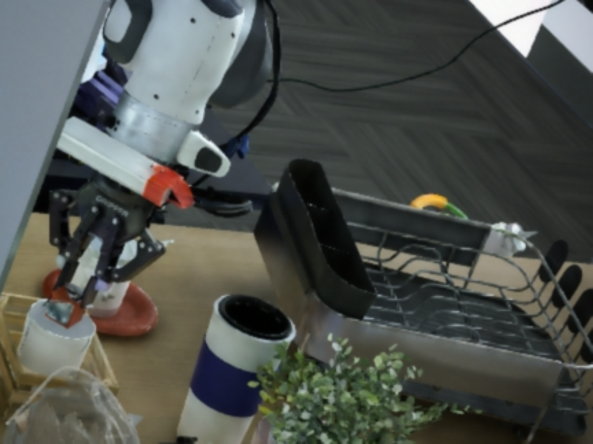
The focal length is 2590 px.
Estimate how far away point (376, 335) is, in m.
2.854
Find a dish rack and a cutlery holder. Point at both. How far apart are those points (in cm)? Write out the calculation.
Dish rack: at (496, 367), depth: about 290.1 cm
Cutlery holder: at (320, 266), depth: about 287.0 cm
Offset in the image plane: about 22.9 cm
Depth offset = 290.1 - 287.0 = 3.1 cm
Distance = sqrt(offset in the image plane^2 + depth offset^2) = sqrt(22.9^2 + 3.1^2) = 23.1 cm
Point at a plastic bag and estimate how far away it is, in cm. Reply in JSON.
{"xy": [70, 417], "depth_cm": 252.9}
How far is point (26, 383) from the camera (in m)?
2.641
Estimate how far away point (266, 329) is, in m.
2.719
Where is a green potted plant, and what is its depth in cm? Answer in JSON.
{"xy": [367, 403], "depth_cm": 255.8}
